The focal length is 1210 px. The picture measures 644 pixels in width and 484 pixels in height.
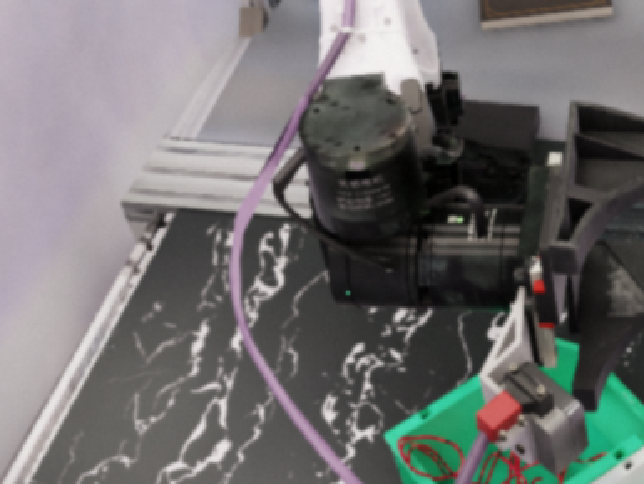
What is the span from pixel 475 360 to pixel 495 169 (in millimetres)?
200

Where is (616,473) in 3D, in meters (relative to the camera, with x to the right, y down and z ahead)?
(0.199, 0.157, 0.814)

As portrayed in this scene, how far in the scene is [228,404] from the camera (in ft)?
3.375

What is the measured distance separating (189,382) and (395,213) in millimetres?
485

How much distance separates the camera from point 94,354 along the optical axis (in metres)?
1.126

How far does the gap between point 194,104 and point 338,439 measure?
46.9 cm

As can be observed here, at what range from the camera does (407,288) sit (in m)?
0.635

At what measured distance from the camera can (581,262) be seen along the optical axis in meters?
0.562

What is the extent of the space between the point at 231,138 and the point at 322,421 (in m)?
0.371

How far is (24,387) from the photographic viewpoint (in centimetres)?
112.0

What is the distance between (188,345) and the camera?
1.081m

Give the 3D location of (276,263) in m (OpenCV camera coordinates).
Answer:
(-0.039, 0.019, 1.123)

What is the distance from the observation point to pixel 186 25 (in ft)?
4.220

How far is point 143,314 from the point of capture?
1.117 m

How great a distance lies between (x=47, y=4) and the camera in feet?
3.447

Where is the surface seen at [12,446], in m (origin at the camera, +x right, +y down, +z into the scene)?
(-0.260, 0.173, 1.118)
